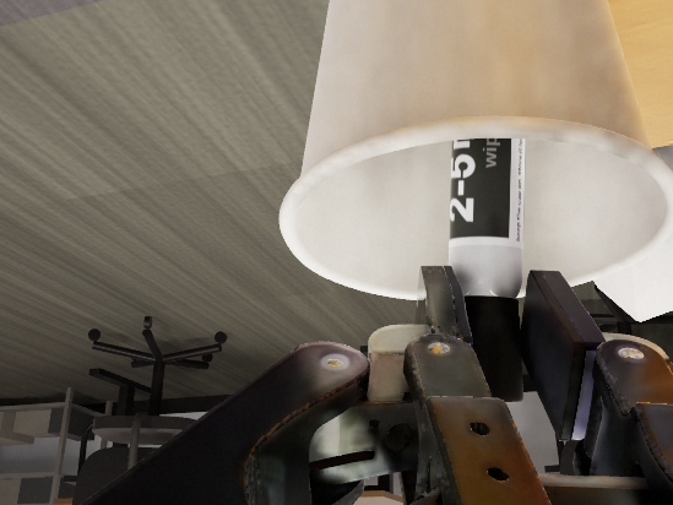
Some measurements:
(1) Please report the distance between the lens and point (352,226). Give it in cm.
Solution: 20.2
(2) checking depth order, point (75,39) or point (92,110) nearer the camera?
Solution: point (75,39)
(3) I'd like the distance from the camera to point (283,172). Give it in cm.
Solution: 213.0
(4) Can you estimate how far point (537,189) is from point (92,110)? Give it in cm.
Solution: 181.6
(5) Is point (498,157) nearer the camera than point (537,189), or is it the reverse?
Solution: point (498,157)
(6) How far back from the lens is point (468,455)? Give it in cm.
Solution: 9.4
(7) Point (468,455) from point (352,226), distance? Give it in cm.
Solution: 11.3
